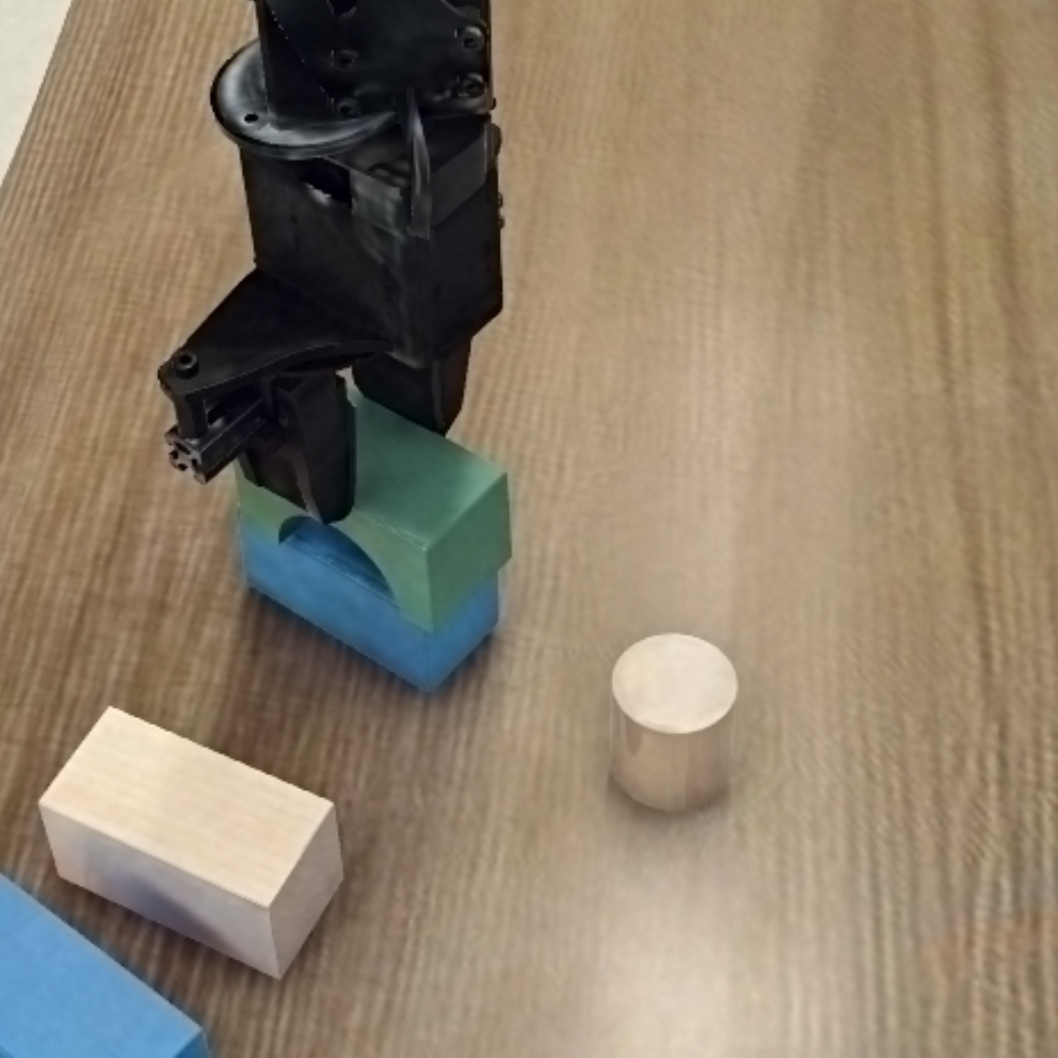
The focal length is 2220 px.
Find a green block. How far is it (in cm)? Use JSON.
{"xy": [426, 485], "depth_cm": 50.7}
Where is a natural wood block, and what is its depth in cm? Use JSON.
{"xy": [161, 823], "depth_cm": 48.2}
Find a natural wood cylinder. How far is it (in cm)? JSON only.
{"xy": [672, 730], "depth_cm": 49.4}
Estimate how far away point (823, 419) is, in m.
0.60
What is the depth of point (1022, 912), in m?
0.49
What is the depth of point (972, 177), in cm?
67.4
